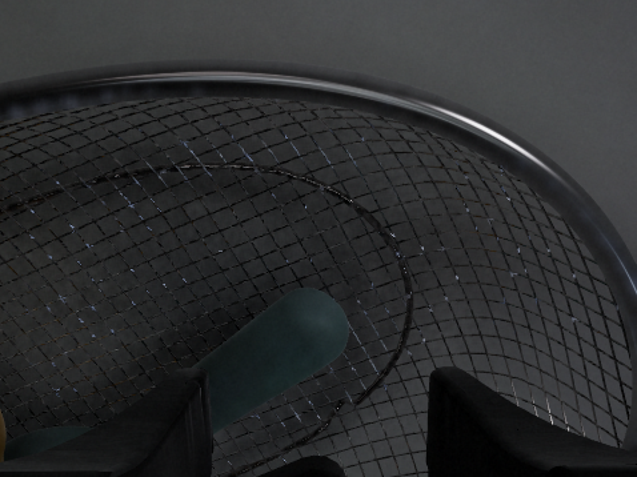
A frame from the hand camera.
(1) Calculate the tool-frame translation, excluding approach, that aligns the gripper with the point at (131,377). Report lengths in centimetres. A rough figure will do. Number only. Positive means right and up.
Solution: -6, -3
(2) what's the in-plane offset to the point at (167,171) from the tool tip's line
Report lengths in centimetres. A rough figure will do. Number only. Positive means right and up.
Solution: -4, 4
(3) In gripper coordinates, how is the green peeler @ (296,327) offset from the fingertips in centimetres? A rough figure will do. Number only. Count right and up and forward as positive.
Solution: 0, 0, 5
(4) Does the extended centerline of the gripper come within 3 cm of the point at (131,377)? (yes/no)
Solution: No
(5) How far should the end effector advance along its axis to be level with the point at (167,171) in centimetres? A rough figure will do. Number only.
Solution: 6
